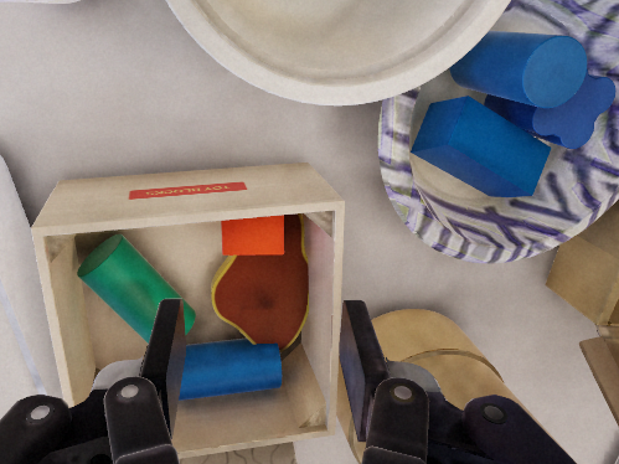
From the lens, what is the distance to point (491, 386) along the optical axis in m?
0.278

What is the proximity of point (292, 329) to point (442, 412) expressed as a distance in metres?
0.173

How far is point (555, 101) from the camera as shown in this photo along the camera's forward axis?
0.233 m

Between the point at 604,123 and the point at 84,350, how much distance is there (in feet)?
0.987

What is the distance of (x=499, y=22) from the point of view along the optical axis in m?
0.277

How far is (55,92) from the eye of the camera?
235mm

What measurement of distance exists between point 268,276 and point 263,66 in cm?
12.3

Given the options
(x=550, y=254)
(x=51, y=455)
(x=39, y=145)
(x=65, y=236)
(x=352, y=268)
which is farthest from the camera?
(x=550, y=254)

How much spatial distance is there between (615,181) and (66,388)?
0.291 m

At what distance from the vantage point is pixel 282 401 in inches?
11.68

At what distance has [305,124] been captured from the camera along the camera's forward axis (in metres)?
0.275

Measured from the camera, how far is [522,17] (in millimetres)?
278

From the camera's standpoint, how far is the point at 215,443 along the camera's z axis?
26.7 cm

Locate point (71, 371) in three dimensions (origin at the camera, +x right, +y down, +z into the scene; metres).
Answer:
(-0.109, 0.064, 0.232)

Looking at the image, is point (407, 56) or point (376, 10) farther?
point (376, 10)

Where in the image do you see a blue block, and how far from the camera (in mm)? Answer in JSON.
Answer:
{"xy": [563, 60], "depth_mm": 227}

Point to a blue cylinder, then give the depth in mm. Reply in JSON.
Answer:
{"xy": [259, 366], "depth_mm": 289}

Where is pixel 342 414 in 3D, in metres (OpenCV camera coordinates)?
(0.018, 0.104, 0.311)

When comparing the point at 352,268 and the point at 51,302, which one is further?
the point at 352,268
